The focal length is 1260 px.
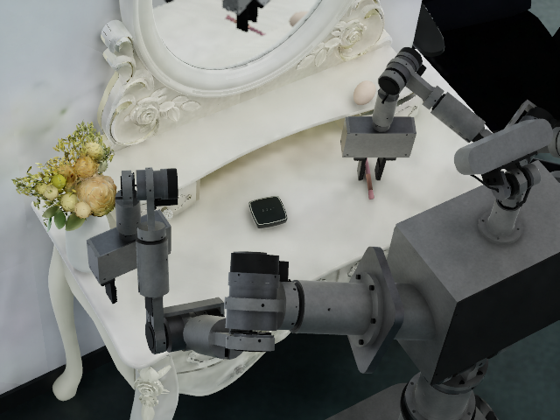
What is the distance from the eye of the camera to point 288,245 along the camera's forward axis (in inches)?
101.78

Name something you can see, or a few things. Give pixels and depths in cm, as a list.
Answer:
- beige makeup sponge (362, 89): 269.1 cm
- black makeup compact (259, 207): 261.2 cm

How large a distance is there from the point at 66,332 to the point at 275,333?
1.924 ft

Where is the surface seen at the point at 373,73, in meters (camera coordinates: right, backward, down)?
(0.205, -2.772, -0.299)

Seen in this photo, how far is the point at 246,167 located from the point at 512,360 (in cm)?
105.7

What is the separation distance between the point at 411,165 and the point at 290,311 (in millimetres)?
922

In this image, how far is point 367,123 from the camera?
8.378 ft

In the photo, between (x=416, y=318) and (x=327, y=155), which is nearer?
(x=416, y=318)

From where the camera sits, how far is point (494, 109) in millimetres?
3256

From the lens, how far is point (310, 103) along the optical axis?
2704 millimetres

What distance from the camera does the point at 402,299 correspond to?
6.439 feet

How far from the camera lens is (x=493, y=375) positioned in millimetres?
3308

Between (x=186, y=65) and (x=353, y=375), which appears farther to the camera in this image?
(x=353, y=375)

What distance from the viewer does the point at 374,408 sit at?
2.85 metres

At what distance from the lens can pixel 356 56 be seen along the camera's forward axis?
9.096 feet

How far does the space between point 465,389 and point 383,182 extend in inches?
23.44

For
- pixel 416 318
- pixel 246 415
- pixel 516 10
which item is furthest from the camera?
pixel 516 10

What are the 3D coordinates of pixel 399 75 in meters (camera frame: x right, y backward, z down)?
(0.230, -2.428, -0.259)
